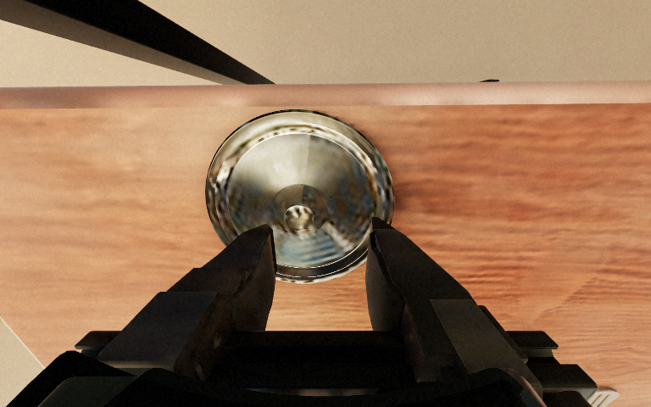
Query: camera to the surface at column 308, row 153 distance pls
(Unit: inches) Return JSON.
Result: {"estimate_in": 3.9}
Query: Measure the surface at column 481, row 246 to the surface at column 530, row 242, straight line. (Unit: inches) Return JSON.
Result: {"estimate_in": 1.1}
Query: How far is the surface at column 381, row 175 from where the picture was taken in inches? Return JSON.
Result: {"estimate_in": 4.0}
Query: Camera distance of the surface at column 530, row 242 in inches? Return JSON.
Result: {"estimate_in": 4.7}
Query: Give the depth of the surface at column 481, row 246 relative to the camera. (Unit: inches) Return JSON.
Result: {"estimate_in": 4.8}
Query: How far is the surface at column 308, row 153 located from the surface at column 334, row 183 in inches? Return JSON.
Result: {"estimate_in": 0.8}
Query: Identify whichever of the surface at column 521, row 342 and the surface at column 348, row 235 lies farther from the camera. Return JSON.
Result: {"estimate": "surface at column 348, row 235"}
